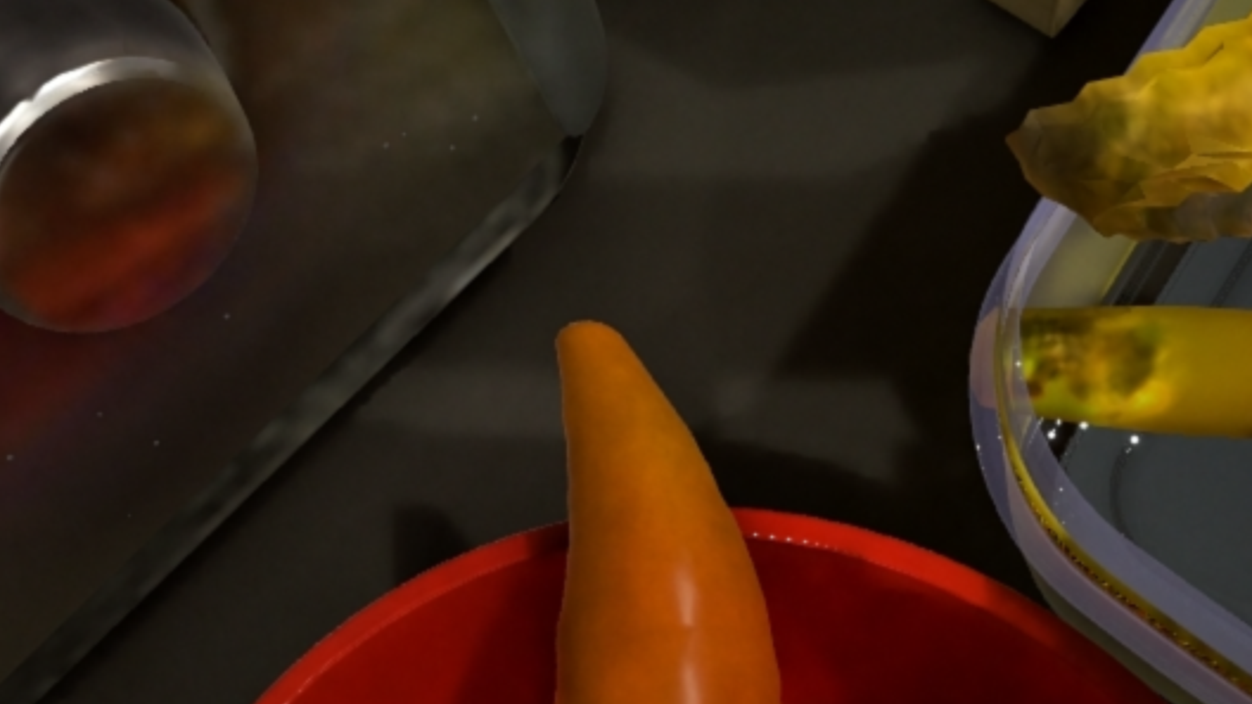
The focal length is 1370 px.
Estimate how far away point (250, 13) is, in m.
0.14
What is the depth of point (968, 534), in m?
0.21
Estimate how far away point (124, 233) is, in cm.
13.0
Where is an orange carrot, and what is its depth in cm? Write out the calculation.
Location: (653, 551)
Opposite edges: (557, 632), (775, 649)
Apparent size = sqrt((775 - 557)**2 + (649 - 632)**2) = 219 px
Real size ~ 2.3 cm
Depth = focal length * real size / apparent size = 1370 * 2.3 / 219 = 14.4 cm
